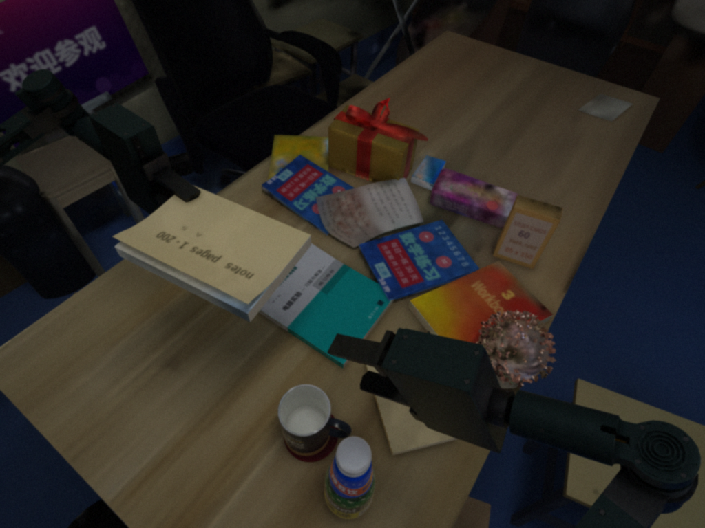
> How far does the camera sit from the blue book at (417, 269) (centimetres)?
That's 90.6 cm.
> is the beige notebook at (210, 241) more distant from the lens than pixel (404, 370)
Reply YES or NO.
YES.
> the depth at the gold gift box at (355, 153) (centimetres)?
Maybe 107.6 cm.
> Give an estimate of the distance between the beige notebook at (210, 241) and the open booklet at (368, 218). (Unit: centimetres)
Around 52.4 cm, point to point.
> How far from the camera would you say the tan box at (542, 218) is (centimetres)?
Its depth is about 84.5 cm.
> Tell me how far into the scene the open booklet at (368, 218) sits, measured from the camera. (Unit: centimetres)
100.3 cm from the camera.
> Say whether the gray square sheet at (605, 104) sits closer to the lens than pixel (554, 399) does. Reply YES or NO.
NO.
